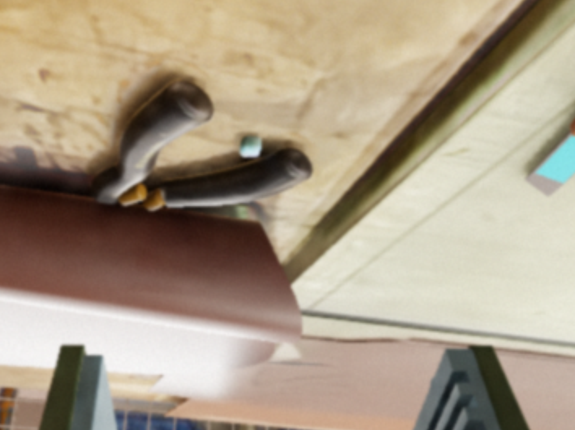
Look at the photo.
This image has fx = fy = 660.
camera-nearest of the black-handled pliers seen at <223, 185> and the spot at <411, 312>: The black-handled pliers seen at <223, 185>.
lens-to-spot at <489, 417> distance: 9cm.
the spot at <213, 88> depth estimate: 33cm.
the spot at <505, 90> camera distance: 30cm.
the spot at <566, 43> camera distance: 27cm.
